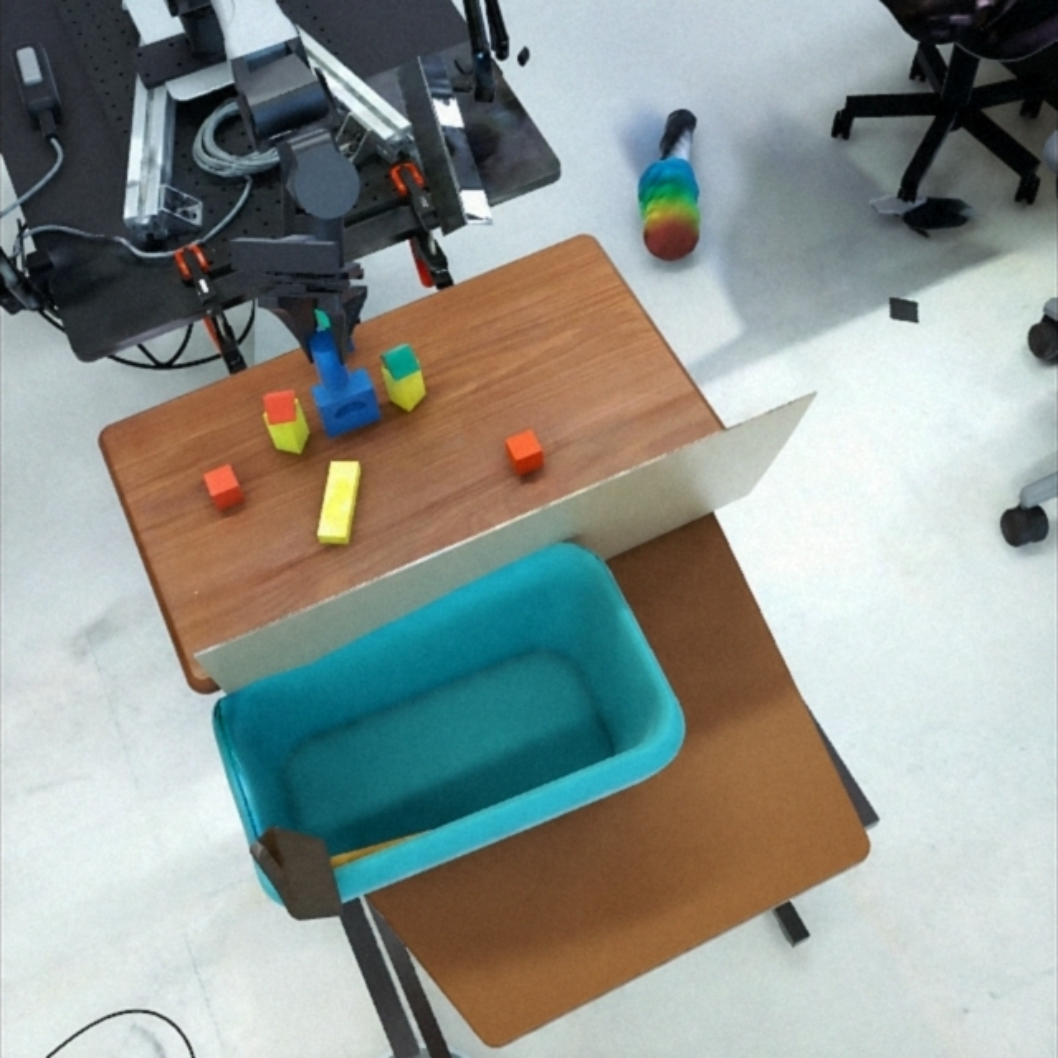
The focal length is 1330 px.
<question>Any idea how far the coiled grey cable located at (220, 159) is from the cardboard panel located at (710, 467)?
A. 0.35 metres
B. 0.71 metres
C. 0.17 metres</question>
<answer>B</answer>
<question>Tell me how wide the teal tub is.
A. 0.12 metres
B. 0.24 metres
C. 0.06 metres</question>
<answer>B</answer>
<question>Along whichever side is longest, how long is the teal tub?
A. 0.74 metres
B. 0.41 metres</question>
<answer>B</answer>
<question>Between the blue cylinder located at (336, 381) and the coiled grey cable located at (220, 159), what's closest to the camera?
A. the blue cylinder
B. the coiled grey cable</question>
<answer>A</answer>
